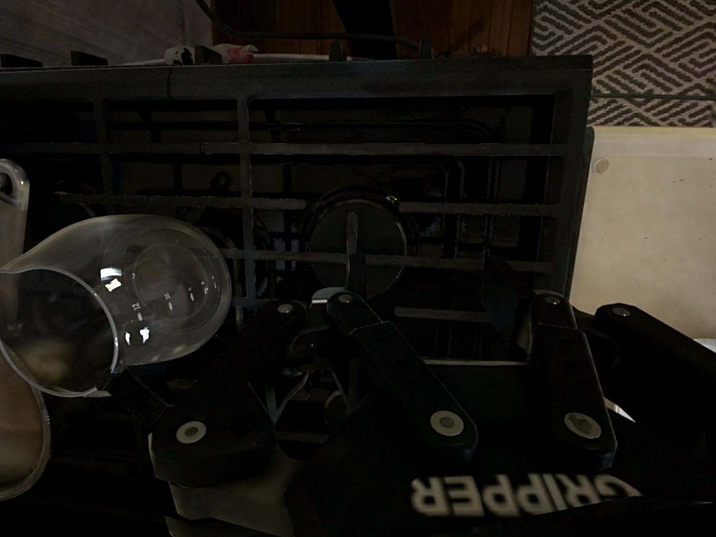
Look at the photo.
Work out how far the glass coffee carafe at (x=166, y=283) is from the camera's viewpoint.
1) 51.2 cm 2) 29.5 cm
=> 2) 29.5 cm
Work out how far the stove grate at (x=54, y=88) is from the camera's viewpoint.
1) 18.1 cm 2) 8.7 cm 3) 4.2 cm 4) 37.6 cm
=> 4) 37.6 cm
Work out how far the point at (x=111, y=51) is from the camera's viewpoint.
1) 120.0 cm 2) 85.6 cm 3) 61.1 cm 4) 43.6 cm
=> 2) 85.6 cm
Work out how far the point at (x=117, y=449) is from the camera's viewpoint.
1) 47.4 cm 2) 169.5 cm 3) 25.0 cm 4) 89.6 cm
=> 1) 47.4 cm
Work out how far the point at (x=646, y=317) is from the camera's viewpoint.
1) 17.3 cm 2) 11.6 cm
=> 2) 11.6 cm
